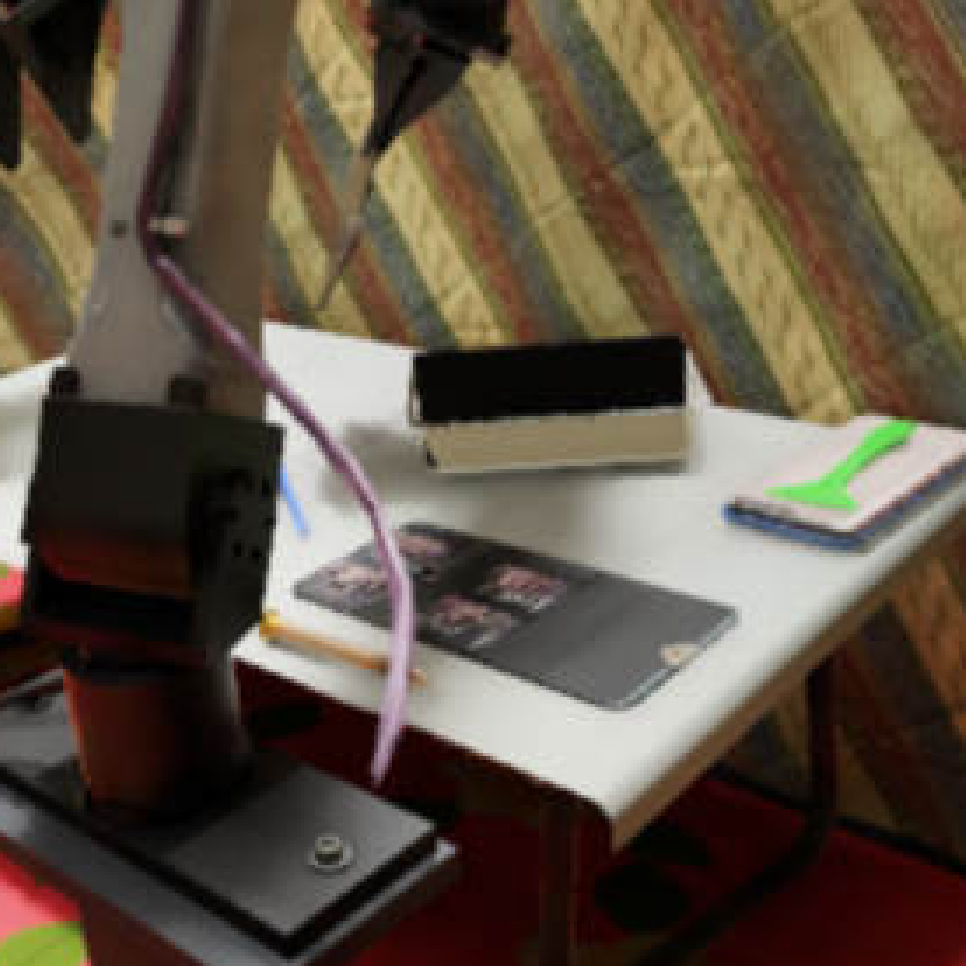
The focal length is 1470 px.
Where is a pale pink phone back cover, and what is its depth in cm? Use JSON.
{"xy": [946, 453], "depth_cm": 78.7}
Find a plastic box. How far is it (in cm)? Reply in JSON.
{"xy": [677, 428], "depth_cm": 83.8}
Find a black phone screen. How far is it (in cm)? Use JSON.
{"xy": [568, 372], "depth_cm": 83.5}
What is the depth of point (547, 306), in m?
1.022
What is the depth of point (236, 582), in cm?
51.1
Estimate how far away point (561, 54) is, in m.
0.971
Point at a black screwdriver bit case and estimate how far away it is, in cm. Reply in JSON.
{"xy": [621, 652], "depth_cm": 65.5}
